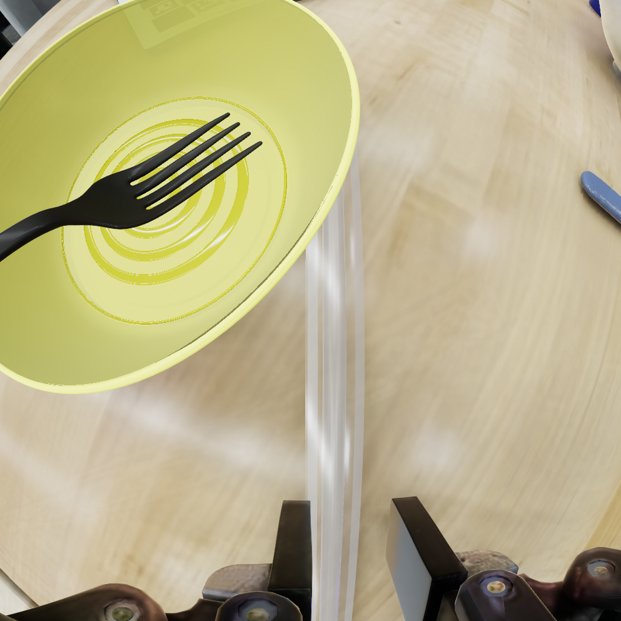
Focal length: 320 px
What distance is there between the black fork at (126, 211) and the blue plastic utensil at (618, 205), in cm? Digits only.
20.0
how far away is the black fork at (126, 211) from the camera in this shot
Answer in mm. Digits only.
80
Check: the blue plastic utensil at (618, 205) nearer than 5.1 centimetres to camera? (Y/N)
N
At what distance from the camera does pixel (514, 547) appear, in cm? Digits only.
8.5
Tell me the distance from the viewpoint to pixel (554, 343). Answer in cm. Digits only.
9.4
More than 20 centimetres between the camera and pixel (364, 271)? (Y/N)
N
